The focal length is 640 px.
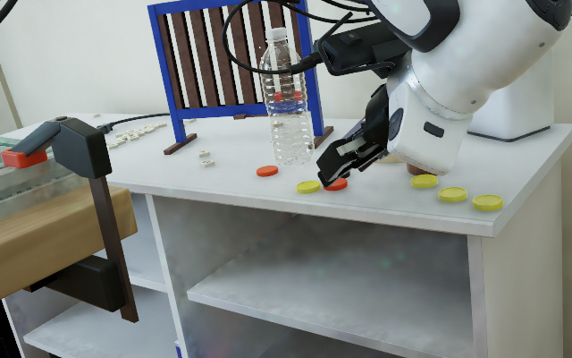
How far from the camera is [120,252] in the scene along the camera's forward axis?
534 millimetres

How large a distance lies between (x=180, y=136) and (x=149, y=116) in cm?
29.5

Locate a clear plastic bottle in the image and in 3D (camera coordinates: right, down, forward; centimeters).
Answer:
[290,96], at (0.6, -11.5, 88.8)

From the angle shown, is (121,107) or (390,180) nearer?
(390,180)

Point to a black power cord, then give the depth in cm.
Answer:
(105,128), 132.0 cm

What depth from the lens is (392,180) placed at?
2.668 feet

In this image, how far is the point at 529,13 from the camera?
1.614ft

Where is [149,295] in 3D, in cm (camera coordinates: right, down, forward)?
(-33.1, 28.4, 154.8)

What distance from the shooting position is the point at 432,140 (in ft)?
1.945

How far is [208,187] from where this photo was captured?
0.897 m

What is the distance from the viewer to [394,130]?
23.52 inches

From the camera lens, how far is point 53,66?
1715 millimetres

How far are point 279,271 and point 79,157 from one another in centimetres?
57.6

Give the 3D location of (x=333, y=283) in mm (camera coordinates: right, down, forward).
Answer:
(73, 159, 975)

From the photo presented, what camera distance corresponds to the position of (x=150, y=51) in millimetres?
1465

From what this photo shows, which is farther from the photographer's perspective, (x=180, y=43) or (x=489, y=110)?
(x=180, y=43)

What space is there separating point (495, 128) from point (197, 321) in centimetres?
57.9

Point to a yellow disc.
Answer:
(495, 200)

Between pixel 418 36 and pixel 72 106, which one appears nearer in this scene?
pixel 418 36

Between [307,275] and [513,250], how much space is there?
344 millimetres
